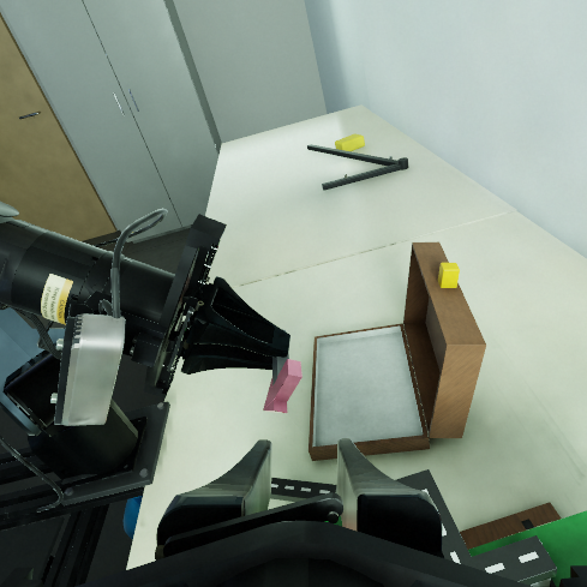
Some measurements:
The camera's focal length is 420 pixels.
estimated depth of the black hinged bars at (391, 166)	1166 mm
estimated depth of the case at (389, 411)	513 mm
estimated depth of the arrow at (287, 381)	279 mm
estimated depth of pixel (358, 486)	137 mm
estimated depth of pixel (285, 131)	1924 mm
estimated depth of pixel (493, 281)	675 mm
